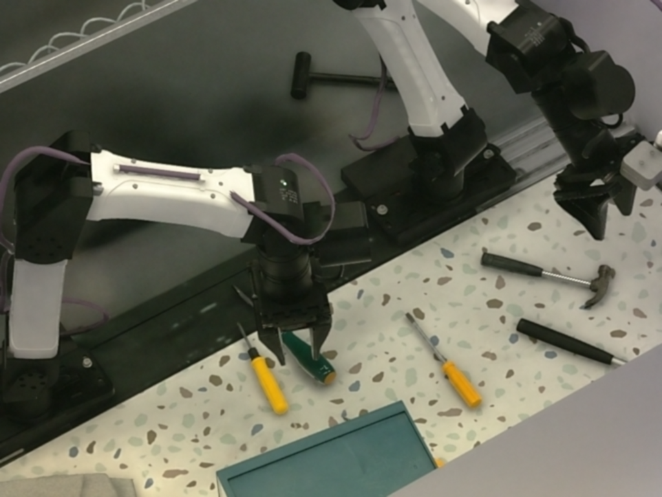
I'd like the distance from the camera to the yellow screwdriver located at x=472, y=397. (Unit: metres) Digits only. 2.44
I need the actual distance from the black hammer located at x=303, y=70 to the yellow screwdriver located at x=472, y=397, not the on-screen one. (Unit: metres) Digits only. 0.57
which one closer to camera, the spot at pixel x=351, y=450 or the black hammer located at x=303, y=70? spot at pixel x=351, y=450
